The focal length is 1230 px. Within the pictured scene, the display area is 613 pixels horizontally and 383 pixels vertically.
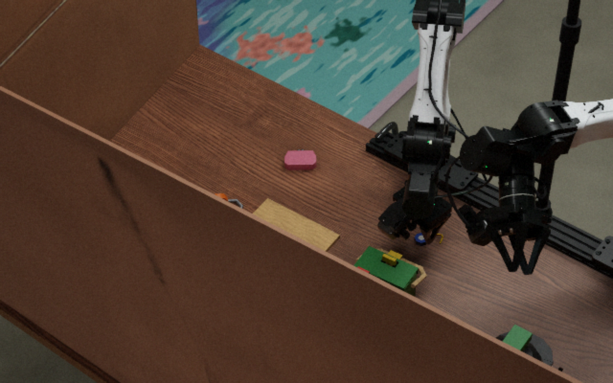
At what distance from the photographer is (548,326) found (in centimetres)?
229.4

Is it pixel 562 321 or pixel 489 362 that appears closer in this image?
pixel 489 362

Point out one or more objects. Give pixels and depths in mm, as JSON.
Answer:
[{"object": "pink block", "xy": [294, 161], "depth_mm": 2591}]

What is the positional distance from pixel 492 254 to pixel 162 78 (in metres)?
0.874

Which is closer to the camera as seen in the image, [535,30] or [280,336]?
[280,336]

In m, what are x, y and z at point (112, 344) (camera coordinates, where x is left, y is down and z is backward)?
(0.335, 0.264, -2.117)

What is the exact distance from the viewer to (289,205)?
2530mm

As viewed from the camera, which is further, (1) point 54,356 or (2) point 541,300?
(1) point 54,356

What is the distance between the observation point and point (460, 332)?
4.442 feet

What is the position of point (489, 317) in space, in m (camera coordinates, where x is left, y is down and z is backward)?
(-0.346, 0.238, -2.314)

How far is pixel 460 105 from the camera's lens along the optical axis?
3801mm

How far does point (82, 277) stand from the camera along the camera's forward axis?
1981 millimetres

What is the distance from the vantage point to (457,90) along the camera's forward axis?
12.631 ft

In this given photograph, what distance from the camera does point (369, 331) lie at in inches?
58.42

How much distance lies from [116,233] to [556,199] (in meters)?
2.009

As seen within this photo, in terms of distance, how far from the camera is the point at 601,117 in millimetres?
1939

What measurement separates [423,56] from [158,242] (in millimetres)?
745

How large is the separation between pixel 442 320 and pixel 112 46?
138.1 cm
